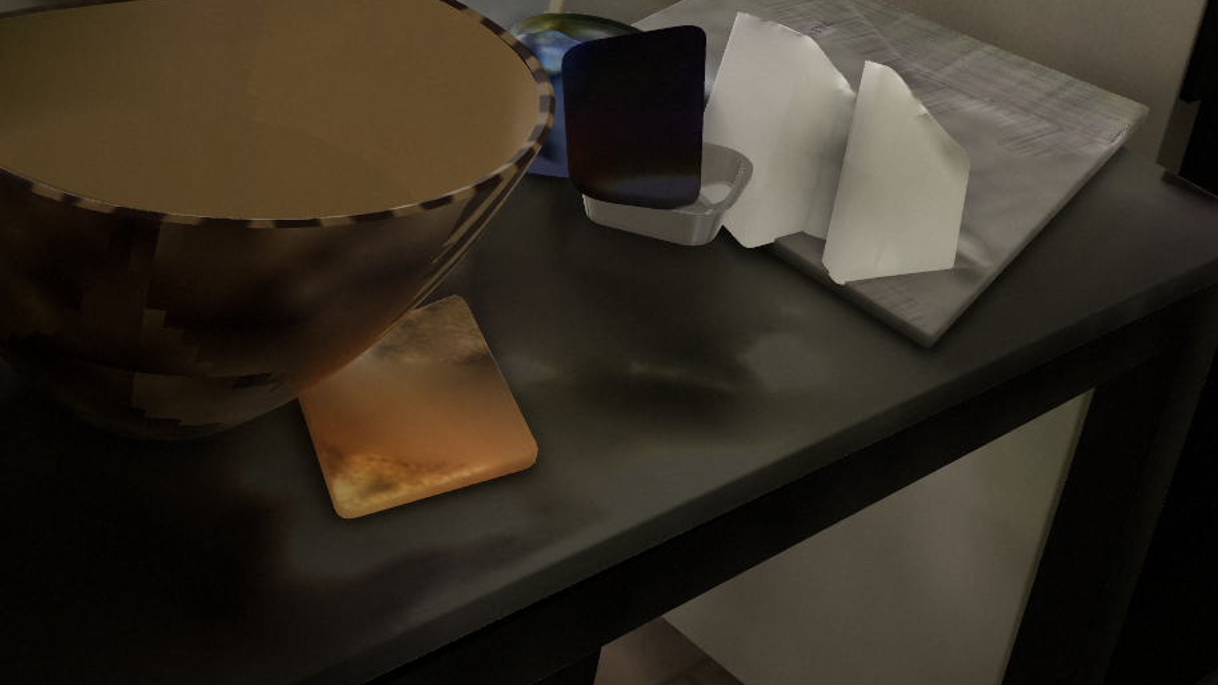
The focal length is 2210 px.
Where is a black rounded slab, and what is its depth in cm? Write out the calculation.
Pixel: (657, 112)
Edges: (565, 117), (703, 117)
Size in the image = 703 - 565 = 138 px
Real size ≈ 8.2 cm
Distance from the camera = focal length · real size / size in the image = 2210 · 8.2 / 138 = 131.3 cm
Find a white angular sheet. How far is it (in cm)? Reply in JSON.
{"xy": [886, 187], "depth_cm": 126.7}
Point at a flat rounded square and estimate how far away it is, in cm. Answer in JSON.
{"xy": [375, 420], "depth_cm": 101.9}
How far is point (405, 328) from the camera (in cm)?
109.3
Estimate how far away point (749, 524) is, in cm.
108.6
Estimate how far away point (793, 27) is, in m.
1.525
